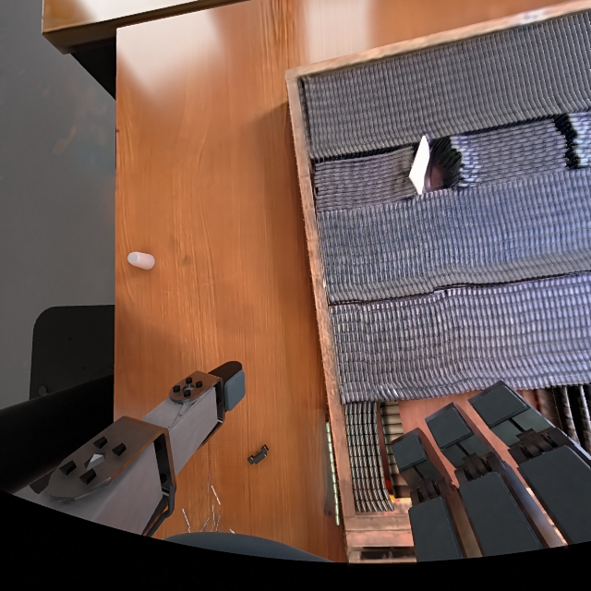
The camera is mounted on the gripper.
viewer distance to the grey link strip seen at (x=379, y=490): 0.16m
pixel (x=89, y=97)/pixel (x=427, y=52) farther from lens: Pixel (x=89, y=97)
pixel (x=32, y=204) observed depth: 1.16m
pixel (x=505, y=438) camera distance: 0.12m
